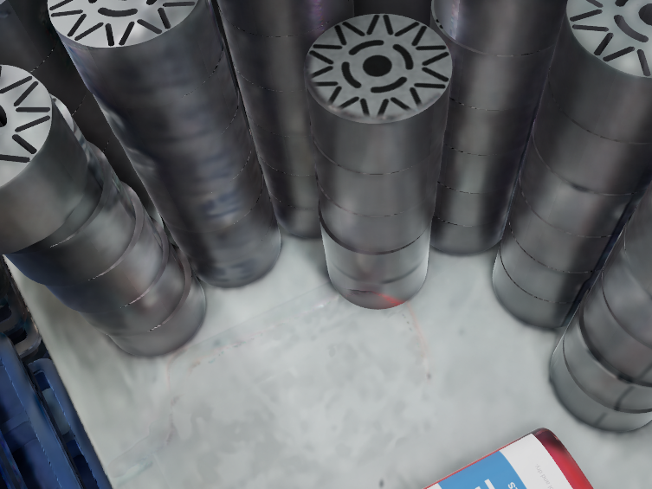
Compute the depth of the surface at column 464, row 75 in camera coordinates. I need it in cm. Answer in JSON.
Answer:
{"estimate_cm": 37.3}
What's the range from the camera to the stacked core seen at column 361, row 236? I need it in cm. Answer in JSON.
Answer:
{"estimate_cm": 42.7}
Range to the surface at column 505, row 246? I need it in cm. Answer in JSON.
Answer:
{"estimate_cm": 46.3}
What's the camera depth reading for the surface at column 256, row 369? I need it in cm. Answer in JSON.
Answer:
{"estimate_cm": 49.5}
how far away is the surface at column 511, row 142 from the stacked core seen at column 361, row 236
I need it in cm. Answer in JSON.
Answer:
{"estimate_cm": 10.4}
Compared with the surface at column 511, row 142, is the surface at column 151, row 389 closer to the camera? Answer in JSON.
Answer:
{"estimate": false}
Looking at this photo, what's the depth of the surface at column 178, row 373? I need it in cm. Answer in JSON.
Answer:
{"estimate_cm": 49.7}
